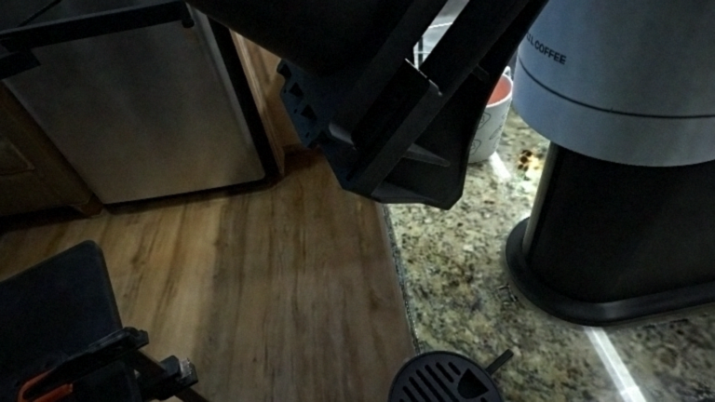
The black slotted disc located at [427, 361] lies at roughly 33 cm from the camera.
The spot at pixel [263, 28] has a depth from the camera of 12 cm.
Out of the spot at pixel [126, 70] and the spot at pixel [448, 105], closest to the camera is the spot at pixel [448, 105].
Of the pair the spot at pixel [636, 99] and the spot at pixel [490, 153], the one farther out is the spot at pixel [490, 153].
Going straight from the black slotted disc located at [427, 361] to the spot at pixel [151, 38] covers 141 cm.
The distance of the spot at pixel [490, 153] from the spot at pixel [636, 99] is about 33 cm.
The distance from the spot at pixel [448, 105] to the spot at pixel [311, 112] is 6 cm.
